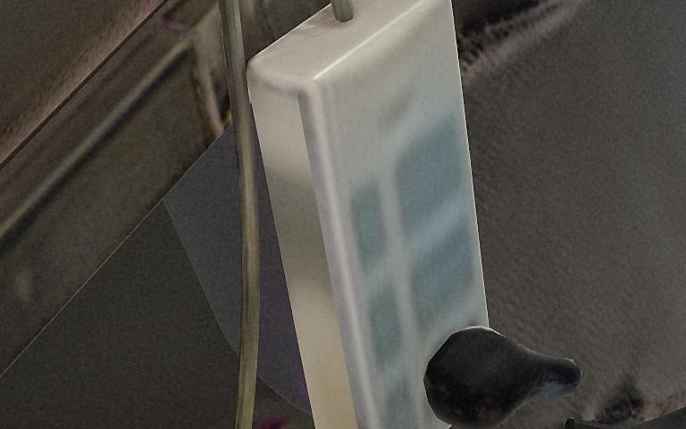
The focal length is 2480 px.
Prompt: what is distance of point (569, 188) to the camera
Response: Approx. 112.9 cm.

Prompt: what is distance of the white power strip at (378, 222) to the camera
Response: Approx. 83.6 cm.

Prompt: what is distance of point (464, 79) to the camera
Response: Approx. 108.9 cm.

